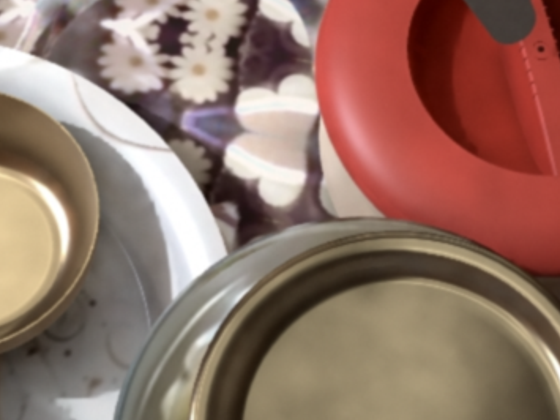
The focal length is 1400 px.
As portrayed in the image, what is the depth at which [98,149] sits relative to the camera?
0.66 m

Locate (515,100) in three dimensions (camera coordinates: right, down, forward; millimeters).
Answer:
(103, -48, 607)

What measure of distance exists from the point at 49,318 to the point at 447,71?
0.20 metres

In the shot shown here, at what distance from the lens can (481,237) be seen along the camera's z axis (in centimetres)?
56.6

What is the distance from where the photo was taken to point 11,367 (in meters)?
0.64

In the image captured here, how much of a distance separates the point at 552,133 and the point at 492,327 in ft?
0.36

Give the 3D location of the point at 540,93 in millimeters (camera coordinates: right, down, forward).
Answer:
(109, -49, 581)

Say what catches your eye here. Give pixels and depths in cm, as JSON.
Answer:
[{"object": "round metal lid", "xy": [369, 373], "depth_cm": 49.6}]

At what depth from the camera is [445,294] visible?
20.08 inches

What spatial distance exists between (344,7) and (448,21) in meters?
0.05

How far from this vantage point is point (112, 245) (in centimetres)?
66.5

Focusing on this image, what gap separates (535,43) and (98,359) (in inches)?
9.53

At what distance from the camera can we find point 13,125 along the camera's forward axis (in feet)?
2.17

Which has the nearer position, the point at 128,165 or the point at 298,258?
the point at 298,258

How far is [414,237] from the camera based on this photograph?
1.671 feet

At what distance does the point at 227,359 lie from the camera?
19.21 inches
